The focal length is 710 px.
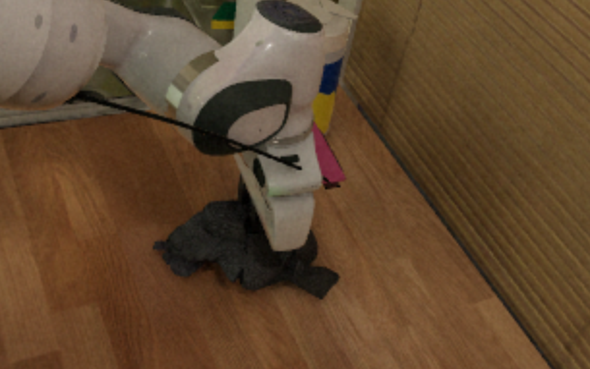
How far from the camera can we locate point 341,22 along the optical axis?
1014 mm

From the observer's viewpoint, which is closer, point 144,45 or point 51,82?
point 51,82

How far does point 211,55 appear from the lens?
0.68 meters

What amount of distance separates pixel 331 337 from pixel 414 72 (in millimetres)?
439

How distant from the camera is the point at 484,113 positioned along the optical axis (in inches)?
37.14

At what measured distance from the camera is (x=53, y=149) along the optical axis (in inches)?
40.41

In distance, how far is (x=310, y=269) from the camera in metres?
0.92

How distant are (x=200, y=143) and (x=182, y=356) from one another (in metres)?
0.28

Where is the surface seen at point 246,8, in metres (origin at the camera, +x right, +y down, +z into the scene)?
(-0.077, -0.285, 1.149)

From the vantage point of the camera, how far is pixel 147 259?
913mm

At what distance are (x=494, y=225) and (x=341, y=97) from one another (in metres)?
0.38

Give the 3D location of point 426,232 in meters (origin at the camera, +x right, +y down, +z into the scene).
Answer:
(0.192, 0.070, 1.018)

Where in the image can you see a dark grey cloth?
[233, 246]

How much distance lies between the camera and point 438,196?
3.553ft

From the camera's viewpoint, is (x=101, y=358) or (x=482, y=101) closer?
(x=101, y=358)

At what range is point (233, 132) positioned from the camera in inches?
26.34

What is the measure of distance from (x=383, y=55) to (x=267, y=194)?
488mm
